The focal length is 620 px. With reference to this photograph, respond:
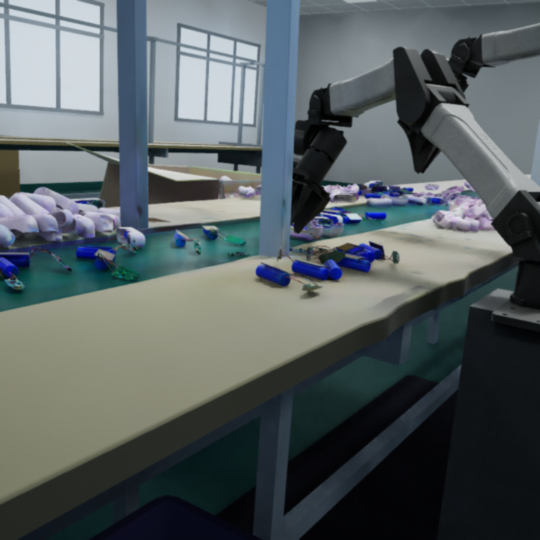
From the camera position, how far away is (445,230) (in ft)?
4.89

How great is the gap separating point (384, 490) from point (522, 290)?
1.08 m

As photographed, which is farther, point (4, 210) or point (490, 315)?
point (4, 210)

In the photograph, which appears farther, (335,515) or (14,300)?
(335,515)

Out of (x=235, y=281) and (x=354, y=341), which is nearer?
(x=354, y=341)

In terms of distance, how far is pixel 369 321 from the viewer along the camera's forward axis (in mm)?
712

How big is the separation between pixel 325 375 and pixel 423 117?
1.29 m

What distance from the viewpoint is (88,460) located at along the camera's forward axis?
38.5cm

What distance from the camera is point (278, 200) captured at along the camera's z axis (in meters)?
1.02

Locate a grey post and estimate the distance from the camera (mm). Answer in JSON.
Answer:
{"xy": [283, 113], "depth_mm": 988}

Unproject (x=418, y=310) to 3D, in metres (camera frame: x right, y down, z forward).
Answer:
(0.203, 0.055, 0.849)

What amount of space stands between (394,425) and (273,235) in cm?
87.3

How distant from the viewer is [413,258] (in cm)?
111.3

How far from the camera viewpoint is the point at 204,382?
1.668 ft

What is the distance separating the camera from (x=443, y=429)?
2.11 meters

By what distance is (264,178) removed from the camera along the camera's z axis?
1.02 m

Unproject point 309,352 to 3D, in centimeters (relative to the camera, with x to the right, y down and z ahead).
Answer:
(3.9, 8.1, 60.5)

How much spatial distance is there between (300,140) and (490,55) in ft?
1.33

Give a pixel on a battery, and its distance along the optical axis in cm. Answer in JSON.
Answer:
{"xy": [374, 247], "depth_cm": 109.9}
